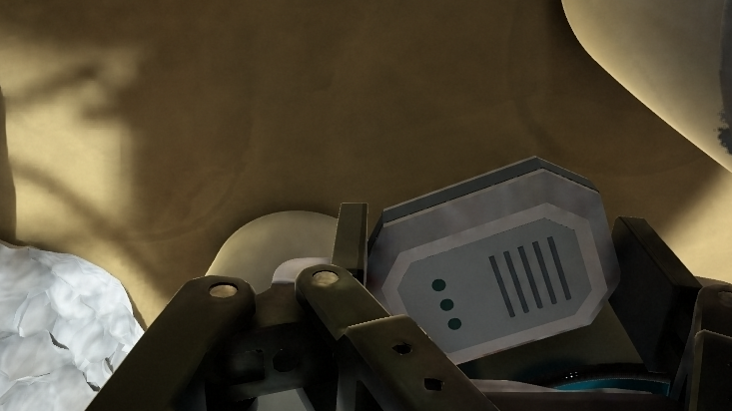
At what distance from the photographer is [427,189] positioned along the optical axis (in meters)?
0.239

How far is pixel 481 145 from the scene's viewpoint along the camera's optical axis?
0.231 metres

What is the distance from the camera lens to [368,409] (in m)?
0.100

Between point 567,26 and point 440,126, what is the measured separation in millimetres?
54

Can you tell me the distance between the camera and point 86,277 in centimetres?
25.2

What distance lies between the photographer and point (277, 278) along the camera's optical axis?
0.131 metres

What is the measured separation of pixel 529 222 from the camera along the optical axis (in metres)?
0.145

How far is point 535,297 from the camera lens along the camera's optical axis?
0.500 ft

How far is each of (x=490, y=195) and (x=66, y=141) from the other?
0.537ft

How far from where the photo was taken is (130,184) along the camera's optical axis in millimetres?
239

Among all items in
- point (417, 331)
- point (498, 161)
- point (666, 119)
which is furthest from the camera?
point (498, 161)

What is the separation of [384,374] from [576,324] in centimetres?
8.4

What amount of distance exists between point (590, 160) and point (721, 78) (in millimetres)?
137

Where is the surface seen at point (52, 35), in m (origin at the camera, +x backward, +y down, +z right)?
(-0.217, -0.058, -0.106)

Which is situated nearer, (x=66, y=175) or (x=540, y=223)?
(x=540, y=223)

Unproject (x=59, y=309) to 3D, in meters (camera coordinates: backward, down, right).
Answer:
(-0.255, 0.042, -0.123)

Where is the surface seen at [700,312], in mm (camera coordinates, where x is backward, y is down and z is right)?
(-114, 19, 61)

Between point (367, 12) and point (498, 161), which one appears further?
point (498, 161)

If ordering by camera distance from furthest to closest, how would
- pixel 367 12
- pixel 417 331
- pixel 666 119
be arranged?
pixel 367 12 → pixel 666 119 → pixel 417 331

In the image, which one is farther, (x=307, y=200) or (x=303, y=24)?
(x=307, y=200)

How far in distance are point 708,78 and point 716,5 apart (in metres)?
0.012

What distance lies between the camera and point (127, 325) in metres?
0.262

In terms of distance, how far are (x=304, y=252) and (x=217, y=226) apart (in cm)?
5.3
